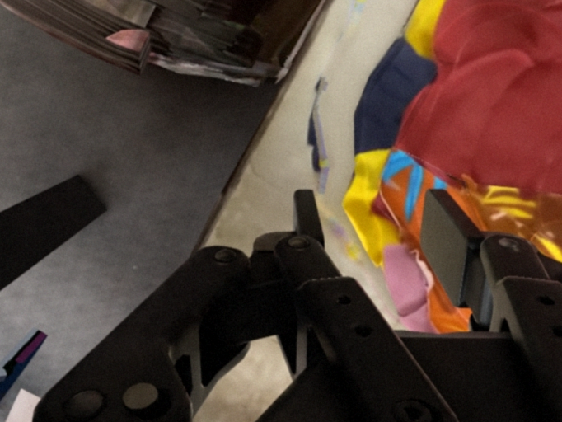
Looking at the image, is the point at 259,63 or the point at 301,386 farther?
the point at 259,63

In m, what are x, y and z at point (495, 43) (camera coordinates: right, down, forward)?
(0.094, -0.074, 0.218)

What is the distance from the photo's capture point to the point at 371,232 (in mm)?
253

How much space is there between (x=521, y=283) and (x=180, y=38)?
18.16 inches

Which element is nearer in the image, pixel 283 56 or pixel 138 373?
pixel 138 373

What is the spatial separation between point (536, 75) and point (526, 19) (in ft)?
0.081

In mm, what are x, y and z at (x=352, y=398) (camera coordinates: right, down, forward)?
(11, 28, 78)

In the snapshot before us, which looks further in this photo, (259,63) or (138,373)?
(259,63)

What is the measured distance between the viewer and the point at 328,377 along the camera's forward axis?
0.282ft

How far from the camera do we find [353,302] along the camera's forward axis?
94 millimetres

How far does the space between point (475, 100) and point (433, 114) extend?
0.018 meters

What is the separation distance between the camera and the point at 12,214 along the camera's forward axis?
0.905 m

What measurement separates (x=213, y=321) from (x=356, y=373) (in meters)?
0.049

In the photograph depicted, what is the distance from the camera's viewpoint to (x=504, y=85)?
22.2 centimetres

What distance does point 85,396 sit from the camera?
0.077 m

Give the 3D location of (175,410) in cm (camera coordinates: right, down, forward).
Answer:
(-1.6, 3.0, 7.7)

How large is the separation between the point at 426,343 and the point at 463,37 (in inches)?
6.67

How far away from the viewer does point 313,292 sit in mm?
97

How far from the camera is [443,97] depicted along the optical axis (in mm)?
227

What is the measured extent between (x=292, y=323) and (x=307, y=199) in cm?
4.3

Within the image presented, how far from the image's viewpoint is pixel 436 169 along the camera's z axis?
23.5cm
